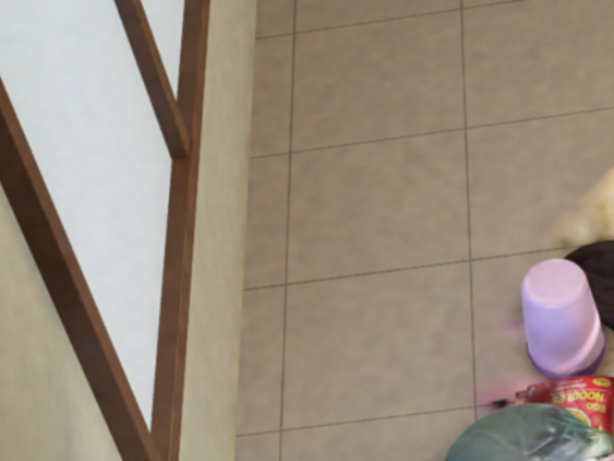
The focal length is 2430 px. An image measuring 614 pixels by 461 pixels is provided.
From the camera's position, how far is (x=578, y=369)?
3633 mm

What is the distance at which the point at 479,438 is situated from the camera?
3.517 m

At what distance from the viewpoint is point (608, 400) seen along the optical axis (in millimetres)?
3573

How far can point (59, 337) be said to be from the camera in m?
2.826

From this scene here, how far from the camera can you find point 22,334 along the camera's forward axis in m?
2.681

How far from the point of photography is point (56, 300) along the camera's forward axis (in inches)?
110.72

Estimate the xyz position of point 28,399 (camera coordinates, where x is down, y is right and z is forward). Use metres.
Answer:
(0.185, -0.305, 2.672)

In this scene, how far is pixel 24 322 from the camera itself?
8.843 feet

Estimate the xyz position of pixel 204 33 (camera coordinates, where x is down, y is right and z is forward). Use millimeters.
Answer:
(-297, -155, 3694)

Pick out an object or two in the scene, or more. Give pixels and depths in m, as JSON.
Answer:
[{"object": "green plastic bag", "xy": [516, 438], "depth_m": 3.504}]

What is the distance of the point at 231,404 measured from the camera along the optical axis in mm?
3720
